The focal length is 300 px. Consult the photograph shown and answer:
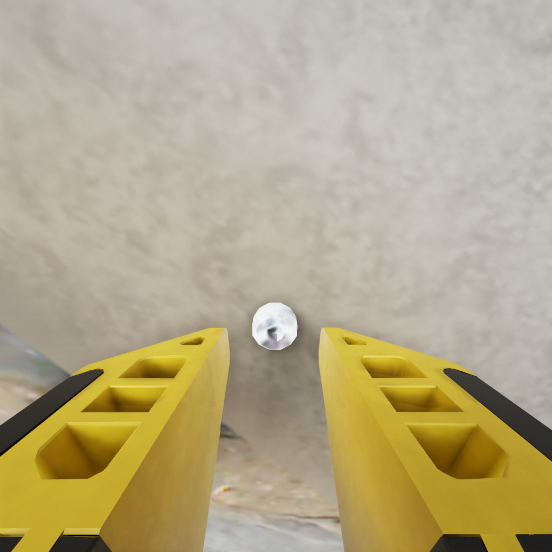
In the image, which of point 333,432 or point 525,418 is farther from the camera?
point 333,432

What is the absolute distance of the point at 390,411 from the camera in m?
0.048

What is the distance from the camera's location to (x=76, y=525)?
30 mm

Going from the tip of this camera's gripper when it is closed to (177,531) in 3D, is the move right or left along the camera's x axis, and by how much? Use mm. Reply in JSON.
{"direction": "left", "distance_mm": 17}

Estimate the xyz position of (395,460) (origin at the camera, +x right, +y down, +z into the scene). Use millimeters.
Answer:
(16, 25, 40)

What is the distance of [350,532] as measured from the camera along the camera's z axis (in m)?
0.063

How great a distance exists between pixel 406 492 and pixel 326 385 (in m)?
0.047

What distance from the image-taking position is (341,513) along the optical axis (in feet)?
0.230

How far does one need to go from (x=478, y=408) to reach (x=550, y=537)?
0.021 meters

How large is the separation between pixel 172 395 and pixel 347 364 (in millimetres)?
36

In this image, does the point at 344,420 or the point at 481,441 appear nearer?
the point at 481,441

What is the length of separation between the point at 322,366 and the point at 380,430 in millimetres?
46

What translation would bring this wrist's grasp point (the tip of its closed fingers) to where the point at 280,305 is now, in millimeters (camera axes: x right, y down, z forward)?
(2, -10, 11)

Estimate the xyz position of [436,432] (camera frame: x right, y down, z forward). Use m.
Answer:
(0.025, 0.024, 0.046)

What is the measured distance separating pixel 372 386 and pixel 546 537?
2.8 cm

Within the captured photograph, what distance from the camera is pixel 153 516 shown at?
4.2 centimetres

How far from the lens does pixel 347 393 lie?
0.062 metres

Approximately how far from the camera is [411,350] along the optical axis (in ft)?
0.233

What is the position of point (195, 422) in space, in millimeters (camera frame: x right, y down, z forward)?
(-16, 30, 60)

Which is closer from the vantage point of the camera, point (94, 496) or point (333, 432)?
point (94, 496)

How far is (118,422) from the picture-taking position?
0.149ft

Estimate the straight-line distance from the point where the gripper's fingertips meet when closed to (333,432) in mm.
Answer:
30

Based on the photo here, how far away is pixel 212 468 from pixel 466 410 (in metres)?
0.061

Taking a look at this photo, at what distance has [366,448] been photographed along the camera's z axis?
0.168ft
